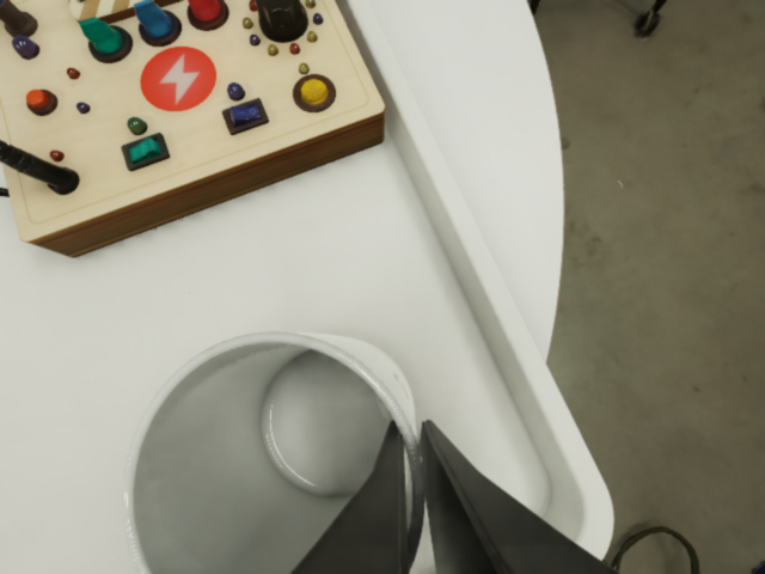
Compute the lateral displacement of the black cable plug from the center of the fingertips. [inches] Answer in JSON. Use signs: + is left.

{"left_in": 6.5}

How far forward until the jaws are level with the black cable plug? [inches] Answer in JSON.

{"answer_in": 4.1}

